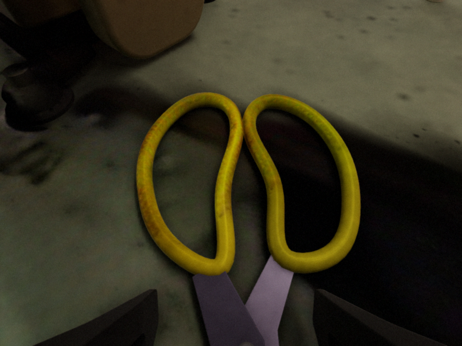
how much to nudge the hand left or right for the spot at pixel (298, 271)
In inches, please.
Estimate: 1.1 in to the right.
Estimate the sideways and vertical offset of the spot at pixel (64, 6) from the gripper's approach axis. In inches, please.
Shift 4.4 in to the left and 5.7 in up.
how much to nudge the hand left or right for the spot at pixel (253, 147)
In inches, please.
Estimate: 0.4 in to the right.
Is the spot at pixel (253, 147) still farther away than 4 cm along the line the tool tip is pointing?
Yes.
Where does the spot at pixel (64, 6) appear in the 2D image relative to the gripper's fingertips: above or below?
In the 2D image, the spot at pixel (64, 6) is above the gripper's fingertips.
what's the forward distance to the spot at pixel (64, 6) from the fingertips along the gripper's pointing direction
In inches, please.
Estimated 4.2 in.
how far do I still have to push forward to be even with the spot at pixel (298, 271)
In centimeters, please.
Close to 1.6 cm.
